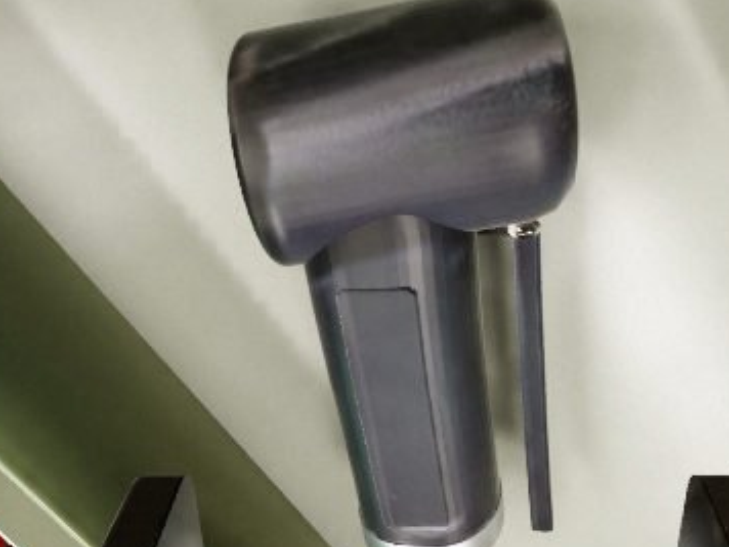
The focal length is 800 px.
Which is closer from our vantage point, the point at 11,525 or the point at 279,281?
the point at 11,525

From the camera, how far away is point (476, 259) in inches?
8.25

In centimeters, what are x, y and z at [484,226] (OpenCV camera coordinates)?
(3.0, -1.2, 19.6)

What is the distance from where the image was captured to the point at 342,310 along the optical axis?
20.4 centimetres

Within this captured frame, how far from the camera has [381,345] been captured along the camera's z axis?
207 mm

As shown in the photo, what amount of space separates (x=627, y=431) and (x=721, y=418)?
3.3cm

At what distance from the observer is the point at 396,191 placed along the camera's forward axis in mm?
182

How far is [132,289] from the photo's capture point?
264mm

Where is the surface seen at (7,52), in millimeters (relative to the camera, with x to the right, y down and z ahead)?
(-101, -63, 233)

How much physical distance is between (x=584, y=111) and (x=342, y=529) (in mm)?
177

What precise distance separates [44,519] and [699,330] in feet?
0.66

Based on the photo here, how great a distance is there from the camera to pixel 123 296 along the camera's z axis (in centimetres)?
26.5

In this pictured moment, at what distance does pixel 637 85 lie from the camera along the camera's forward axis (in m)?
0.22

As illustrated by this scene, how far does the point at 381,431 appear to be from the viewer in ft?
0.73

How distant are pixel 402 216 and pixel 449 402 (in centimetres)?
6.0

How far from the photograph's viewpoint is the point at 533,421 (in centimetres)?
23.9

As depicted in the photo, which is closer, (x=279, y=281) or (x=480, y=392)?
(x=480, y=392)

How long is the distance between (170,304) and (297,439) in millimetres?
66

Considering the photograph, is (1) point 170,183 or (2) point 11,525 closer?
(2) point 11,525

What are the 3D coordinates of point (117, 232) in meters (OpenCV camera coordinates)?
(-0.076, -0.013, 0.256)

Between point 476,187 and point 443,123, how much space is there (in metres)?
0.02
